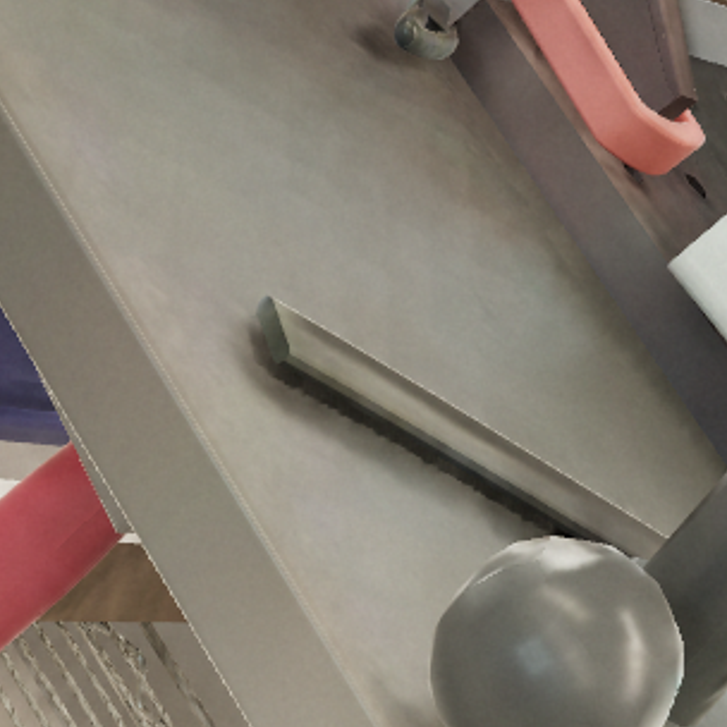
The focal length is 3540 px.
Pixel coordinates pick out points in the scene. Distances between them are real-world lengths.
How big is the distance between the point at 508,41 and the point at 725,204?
0.056 metres

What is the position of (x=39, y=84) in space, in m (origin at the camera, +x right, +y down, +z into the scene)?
(-0.043, -0.037, 0.473)

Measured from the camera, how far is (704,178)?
631 millimetres

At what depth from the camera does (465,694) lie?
1.301 feet

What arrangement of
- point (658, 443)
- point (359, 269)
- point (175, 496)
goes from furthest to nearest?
point (658, 443), point (359, 269), point (175, 496)

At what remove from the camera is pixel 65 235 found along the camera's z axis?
1.489 ft

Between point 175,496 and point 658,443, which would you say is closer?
point 175,496

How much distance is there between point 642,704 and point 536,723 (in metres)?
0.012

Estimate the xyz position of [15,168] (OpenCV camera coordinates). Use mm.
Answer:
(-45, -25, 459)

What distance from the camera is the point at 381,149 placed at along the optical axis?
0.554 meters

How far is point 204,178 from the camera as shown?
494 millimetres

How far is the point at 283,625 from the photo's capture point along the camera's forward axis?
434 millimetres

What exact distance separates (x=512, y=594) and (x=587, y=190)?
8.03 inches

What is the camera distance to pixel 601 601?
39.5cm

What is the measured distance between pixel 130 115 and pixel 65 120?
19 millimetres

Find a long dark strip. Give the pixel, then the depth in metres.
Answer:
(455, 426), 0.491 metres

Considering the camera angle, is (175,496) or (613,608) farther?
(175,496)

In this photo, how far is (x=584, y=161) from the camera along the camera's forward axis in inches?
23.35
